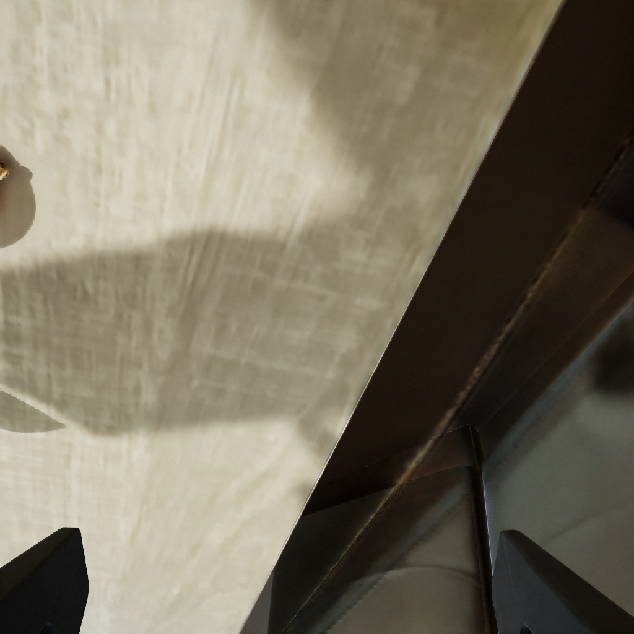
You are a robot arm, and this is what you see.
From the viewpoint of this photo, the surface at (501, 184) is 69.7cm away.
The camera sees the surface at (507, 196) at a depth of 70.7cm.
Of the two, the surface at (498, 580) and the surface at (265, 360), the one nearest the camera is the surface at (498, 580).
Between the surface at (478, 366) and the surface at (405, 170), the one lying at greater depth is the surface at (478, 366).
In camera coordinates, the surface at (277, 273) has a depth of 23.1cm.
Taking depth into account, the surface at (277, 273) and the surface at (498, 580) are 14.0cm apart.
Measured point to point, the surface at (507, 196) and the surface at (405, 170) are 53.9cm apart.
